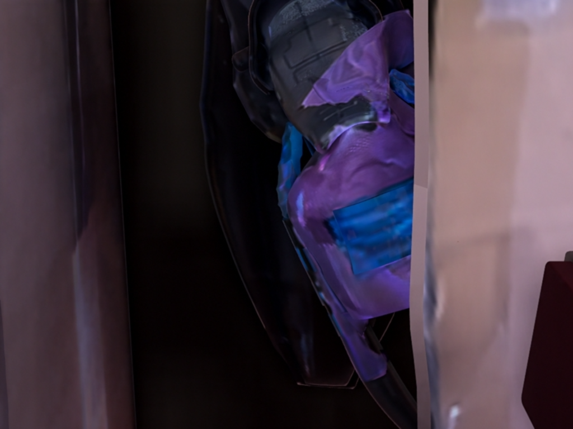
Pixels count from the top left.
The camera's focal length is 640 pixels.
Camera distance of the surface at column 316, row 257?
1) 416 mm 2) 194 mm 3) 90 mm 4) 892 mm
2
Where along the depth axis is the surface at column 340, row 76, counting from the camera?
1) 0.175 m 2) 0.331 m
1
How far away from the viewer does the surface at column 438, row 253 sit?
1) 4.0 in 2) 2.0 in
1
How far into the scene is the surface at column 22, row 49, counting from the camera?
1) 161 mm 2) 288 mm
1
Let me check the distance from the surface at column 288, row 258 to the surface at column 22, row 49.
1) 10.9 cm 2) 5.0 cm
1
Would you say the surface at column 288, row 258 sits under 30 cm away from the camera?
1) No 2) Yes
2
